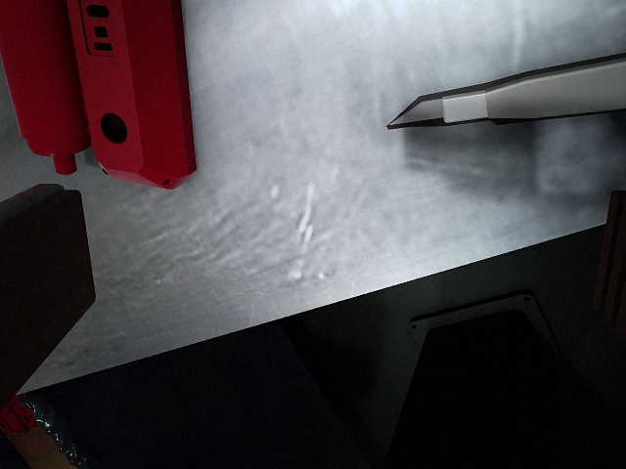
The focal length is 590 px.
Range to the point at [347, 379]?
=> 92.4 cm
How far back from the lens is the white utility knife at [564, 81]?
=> 17.1 cm
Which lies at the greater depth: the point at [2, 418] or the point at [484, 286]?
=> the point at [2, 418]
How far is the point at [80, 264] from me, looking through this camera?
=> 9.2 cm
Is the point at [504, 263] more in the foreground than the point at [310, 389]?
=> yep
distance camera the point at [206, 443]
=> 67.7 cm
